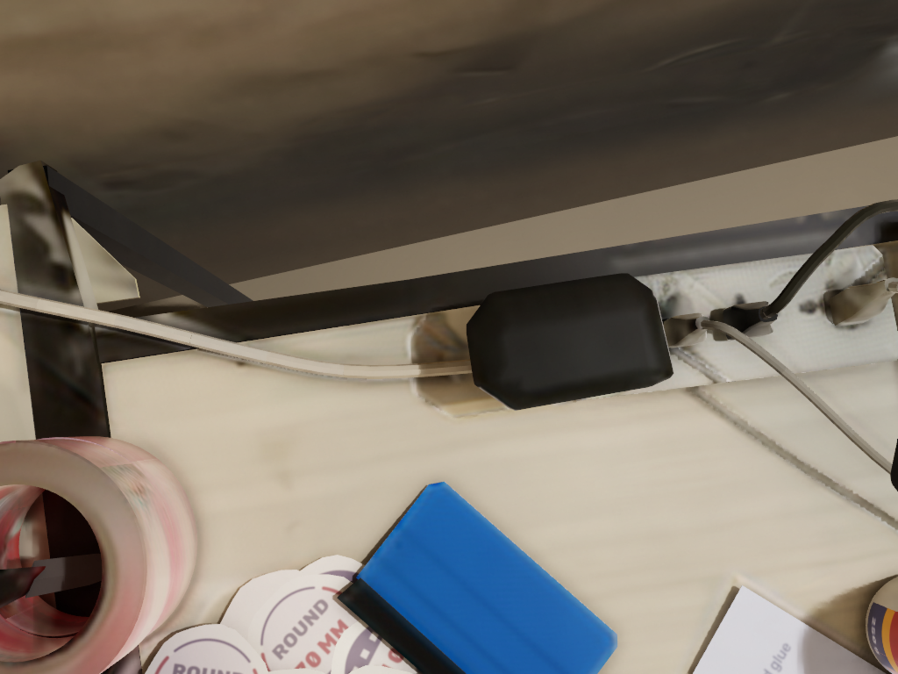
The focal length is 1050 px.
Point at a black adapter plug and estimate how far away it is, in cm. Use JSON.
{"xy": [577, 358], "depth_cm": 51.4}
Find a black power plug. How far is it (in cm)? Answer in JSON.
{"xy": [772, 311], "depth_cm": 50.1}
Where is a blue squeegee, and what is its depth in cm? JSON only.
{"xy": [438, 615], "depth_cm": 55.7}
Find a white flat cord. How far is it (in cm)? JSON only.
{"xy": [177, 337], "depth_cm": 56.6}
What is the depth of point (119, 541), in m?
0.464
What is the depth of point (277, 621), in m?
0.559
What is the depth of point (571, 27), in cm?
66.8
